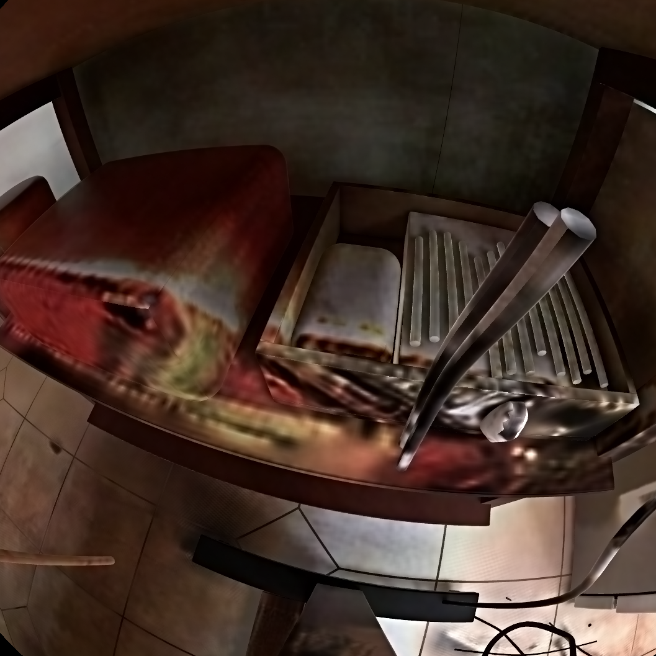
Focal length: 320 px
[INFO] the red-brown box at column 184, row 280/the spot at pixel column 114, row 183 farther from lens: spot at pixel column 114, row 183
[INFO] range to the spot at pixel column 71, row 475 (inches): 26.5
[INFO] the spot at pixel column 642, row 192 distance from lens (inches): 9.5
